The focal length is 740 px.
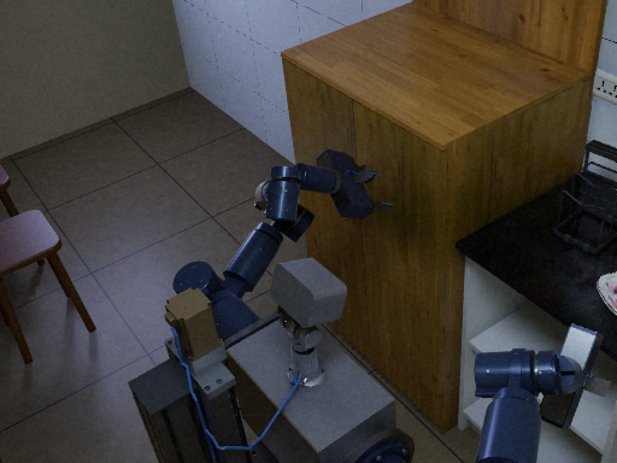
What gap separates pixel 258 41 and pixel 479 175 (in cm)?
193.2

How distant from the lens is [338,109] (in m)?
2.022

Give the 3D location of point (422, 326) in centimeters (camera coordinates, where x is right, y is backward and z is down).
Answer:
(33.1, -214.2, 27.5)

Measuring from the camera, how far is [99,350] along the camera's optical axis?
111.53 inches

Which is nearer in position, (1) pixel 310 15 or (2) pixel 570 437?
(2) pixel 570 437

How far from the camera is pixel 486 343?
6.953ft

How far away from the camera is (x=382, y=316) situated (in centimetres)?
234.0

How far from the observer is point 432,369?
2.207m

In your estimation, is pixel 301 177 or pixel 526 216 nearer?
pixel 301 177

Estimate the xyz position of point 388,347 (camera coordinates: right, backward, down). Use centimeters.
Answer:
(26.1, -240.1, 37.9)

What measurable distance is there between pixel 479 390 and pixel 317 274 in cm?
31.5

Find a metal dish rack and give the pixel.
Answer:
(595, 147)

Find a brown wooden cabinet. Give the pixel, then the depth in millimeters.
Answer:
(412, 224), 1948 millimeters

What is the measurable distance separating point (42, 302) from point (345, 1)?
1.732 metres

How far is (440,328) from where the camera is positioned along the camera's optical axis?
6.767ft

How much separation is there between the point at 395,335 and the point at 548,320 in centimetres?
46.3

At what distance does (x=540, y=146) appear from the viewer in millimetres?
1911

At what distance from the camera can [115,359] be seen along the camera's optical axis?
109.65 inches

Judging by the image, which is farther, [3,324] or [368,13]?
[3,324]
